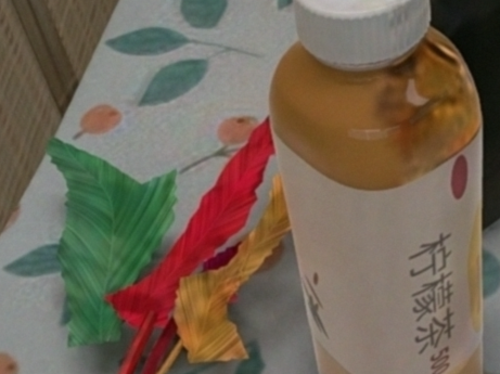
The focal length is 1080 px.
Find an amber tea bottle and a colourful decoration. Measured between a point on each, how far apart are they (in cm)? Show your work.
Amber tea bottle: at (404, 201), depth ≈ 31.3 cm
Colourful decoration: at (92, 262), depth ≈ 46.2 cm
Gap across the image ≈ 10.9 cm
Depth gap = 46.2 - 31.3 = 14.9 cm
Total distance = √(gap across the image² + depth gap²) = √(10.9² + 14.9²) = 18.5 cm
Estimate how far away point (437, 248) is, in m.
0.335
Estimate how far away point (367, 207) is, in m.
0.315
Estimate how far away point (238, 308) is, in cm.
47.2
